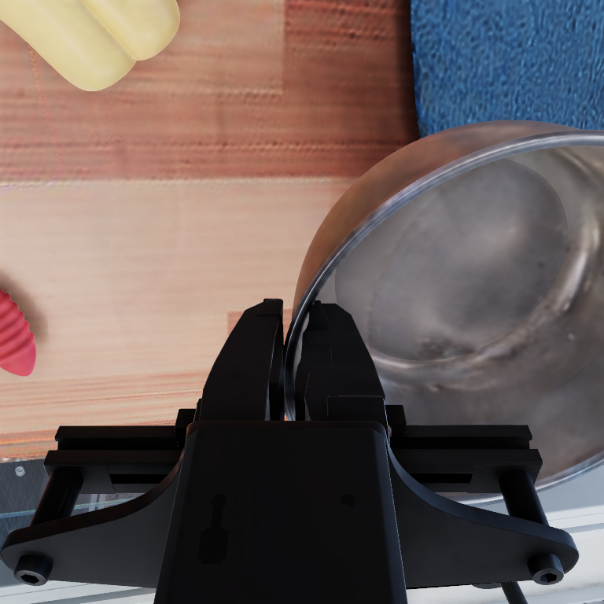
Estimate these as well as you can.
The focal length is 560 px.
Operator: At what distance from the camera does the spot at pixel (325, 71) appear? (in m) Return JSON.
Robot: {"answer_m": 0.188}
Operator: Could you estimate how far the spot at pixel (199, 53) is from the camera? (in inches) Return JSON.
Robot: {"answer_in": 7.1}
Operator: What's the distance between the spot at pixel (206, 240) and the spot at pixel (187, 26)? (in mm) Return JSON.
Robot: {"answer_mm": 75}
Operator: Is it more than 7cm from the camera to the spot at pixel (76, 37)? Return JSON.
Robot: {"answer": true}
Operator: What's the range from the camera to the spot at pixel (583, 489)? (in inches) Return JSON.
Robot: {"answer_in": 15.6}
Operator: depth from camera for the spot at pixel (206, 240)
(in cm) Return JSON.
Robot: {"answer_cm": 21.7}
